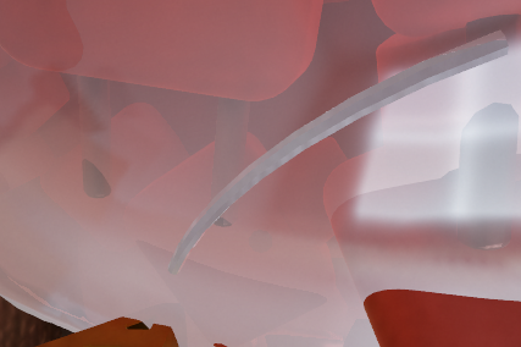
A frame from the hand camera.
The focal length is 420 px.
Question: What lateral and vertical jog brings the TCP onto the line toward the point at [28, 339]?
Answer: 66 millimetres left, 26 millimetres down

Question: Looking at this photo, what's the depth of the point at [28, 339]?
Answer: About 119 millimetres

